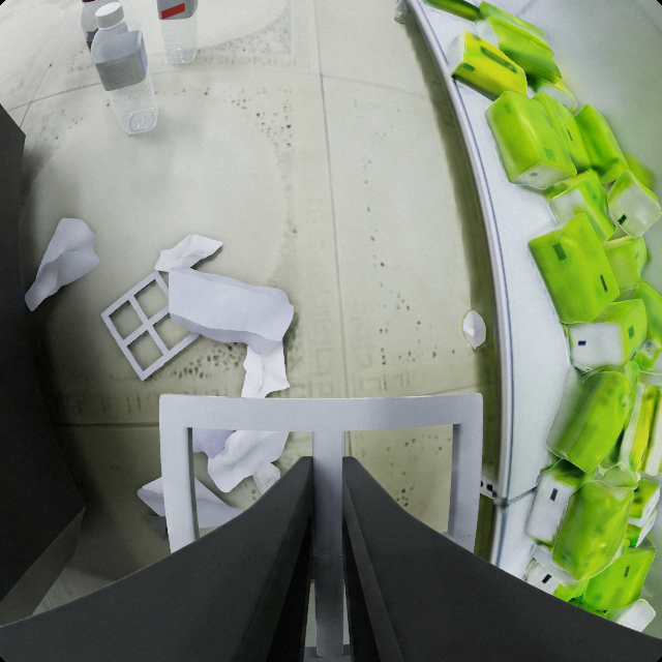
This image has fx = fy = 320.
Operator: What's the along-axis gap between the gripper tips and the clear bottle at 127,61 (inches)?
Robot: 7.7 inches
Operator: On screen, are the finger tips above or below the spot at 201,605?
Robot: above
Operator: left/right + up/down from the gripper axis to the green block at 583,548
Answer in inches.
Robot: 10.3 inches to the right, then 8.4 inches down
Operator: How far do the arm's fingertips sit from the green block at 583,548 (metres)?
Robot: 0.346 metres
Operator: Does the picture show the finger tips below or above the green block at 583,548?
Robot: above
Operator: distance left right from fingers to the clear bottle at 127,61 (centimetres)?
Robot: 20.7 centimetres to the left
